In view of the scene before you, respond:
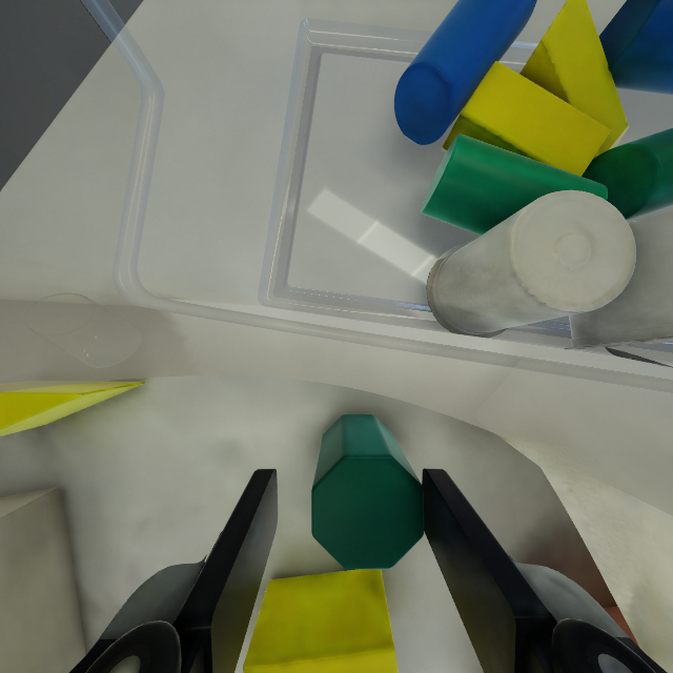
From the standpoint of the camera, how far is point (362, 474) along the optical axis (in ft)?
0.230

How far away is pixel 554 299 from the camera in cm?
6.1

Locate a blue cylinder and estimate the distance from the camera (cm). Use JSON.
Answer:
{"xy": [424, 105], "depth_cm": 9.1}

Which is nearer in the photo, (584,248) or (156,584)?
(156,584)

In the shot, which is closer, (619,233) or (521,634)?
(521,634)

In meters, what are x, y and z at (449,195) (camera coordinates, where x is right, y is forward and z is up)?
(0.047, 0.085, 0.058)

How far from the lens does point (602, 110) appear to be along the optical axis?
9.8 cm

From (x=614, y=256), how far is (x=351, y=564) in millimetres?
127

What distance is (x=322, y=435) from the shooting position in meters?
0.109

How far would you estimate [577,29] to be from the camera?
0.281 ft

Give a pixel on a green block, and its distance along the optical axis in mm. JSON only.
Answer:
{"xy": [382, 514], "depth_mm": 70}

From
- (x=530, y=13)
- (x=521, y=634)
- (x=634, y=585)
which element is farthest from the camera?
(x=530, y=13)

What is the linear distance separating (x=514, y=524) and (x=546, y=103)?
199 mm

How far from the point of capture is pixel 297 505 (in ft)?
0.364

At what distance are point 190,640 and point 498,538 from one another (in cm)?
14.4

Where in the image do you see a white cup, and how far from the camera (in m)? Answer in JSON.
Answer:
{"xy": [589, 265], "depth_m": 0.062}

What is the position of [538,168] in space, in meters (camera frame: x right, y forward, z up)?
(0.077, 0.078, 0.063)

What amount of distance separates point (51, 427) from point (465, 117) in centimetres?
26.0

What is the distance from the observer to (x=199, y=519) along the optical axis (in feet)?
0.368

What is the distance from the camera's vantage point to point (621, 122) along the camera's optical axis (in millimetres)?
103
